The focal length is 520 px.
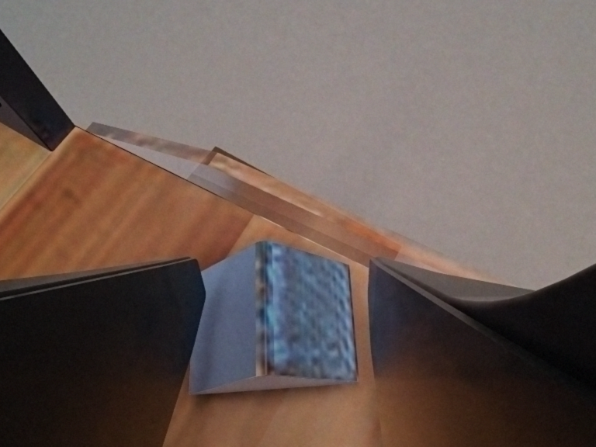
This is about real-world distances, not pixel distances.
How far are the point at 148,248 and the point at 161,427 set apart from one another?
0.060 meters

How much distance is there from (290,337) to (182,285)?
0.089ft

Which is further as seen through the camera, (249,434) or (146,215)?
(146,215)

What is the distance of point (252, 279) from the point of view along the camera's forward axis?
11.4cm

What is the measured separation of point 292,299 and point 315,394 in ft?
0.080

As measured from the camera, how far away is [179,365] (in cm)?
9.6

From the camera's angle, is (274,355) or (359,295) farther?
(359,295)

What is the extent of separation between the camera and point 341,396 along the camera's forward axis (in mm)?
120

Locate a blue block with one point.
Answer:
[274, 316]

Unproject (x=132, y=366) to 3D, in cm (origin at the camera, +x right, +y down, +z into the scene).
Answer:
(-2.4, 2.1, 7.6)

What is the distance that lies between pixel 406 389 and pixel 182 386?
0.077 metres

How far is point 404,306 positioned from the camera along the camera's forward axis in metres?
0.060

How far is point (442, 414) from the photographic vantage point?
43mm

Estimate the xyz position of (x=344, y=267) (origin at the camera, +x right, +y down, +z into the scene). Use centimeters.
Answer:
(1.2, 1.1, 13.1)

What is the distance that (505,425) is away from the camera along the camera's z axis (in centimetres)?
2.8

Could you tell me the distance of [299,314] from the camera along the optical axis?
11.4 centimetres

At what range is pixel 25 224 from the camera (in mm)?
145

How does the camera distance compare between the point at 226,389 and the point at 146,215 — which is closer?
the point at 226,389
